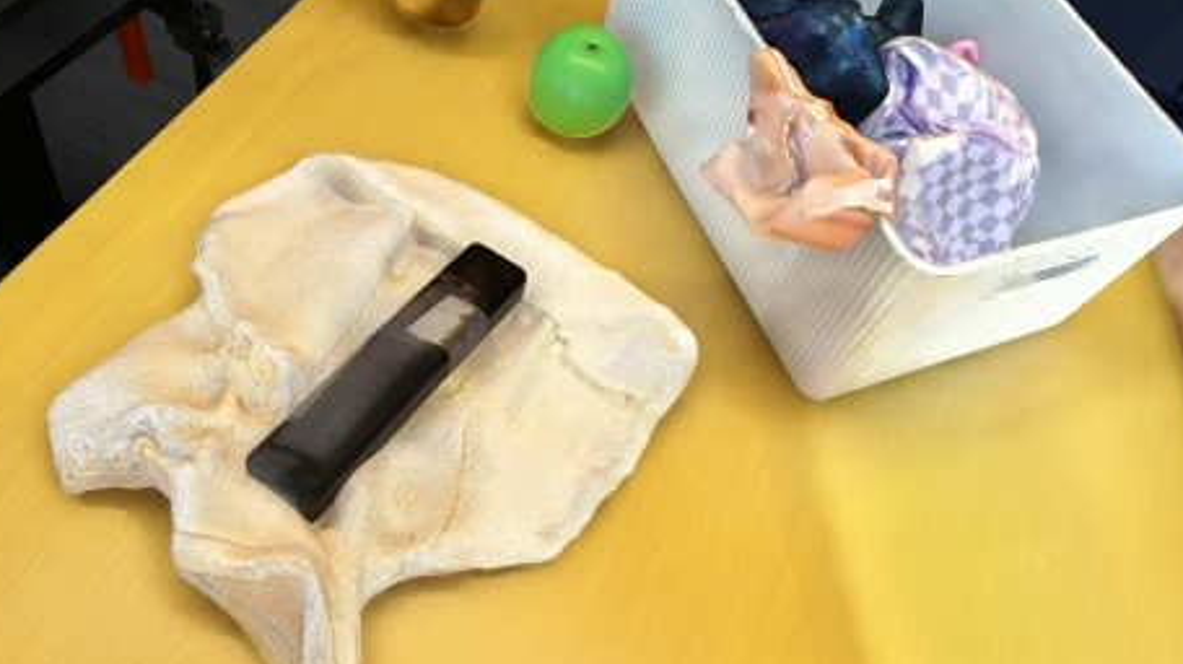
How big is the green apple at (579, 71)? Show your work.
Actual span ≈ 8.0 cm
Edge pixels: (579, 23), (579, 136)
Span in pixels = 136 − 23 = 113 px
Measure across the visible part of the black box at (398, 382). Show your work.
Actual span ≈ 4.7 cm
Edge pixels: (359, 347), (421, 404)
Span in pixels = √((421 − 359)² + (404 − 347)²) = 84 px
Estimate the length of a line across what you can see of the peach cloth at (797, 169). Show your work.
Actual span ≈ 8.0 cm
Edge pixels: (747, 225), (841, 122)
Span in pixels = √((841 − 747)² + (225 − 122)²) = 139 px
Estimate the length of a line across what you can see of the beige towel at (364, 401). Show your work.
Actual span ≈ 26.4 cm
Edge pixels: (197, 257), (549, 559)
Span in pixels = √((549 − 197)² + (559 − 257)²) = 464 px
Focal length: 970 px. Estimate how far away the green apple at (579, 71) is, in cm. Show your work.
Depth = focal length × actual span / span in pixels = 970 × 8.0 / 113 = 68.7 cm
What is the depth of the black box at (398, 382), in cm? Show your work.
Depth = focal length × actual span / span in pixels = 970 × 4.7 / 84 = 54.3 cm
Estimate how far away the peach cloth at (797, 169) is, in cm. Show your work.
Depth = focal length × actual span / span in pixels = 970 × 8.0 / 139 = 55.8 cm
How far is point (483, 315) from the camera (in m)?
0.581
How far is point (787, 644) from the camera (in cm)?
56.4
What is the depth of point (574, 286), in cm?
63.7
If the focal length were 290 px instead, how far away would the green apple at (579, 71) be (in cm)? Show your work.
Depth = focal length × actual span / span in pixels = 290 × 8.0 / 113 = 20.5 cm
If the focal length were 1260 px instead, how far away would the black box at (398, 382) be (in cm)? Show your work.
Depth = focal length × actual span / span in pixels = 1260 × 4.7 / 84 = 70.5 cm
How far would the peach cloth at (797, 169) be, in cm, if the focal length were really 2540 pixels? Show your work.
Depth = focal length × actual span / span in pixels = 2540 × 8.0 / 139 = 146.2 cm
